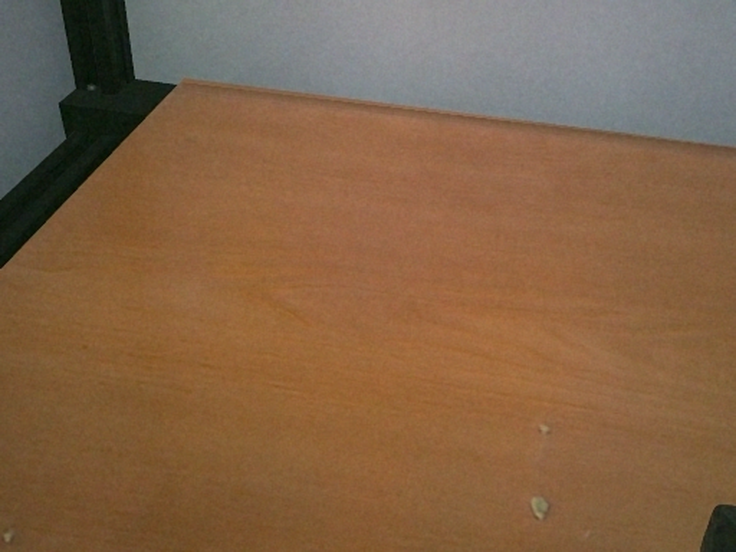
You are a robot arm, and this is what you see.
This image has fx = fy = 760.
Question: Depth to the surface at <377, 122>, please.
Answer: 46.2 cm

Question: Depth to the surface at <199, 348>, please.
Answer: 29.1 cm

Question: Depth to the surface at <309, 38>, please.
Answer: 49.5 cm

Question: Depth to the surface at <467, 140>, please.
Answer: 45.1 cm

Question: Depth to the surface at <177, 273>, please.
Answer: 32.8 cm

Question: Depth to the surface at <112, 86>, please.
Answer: 50.5 cm

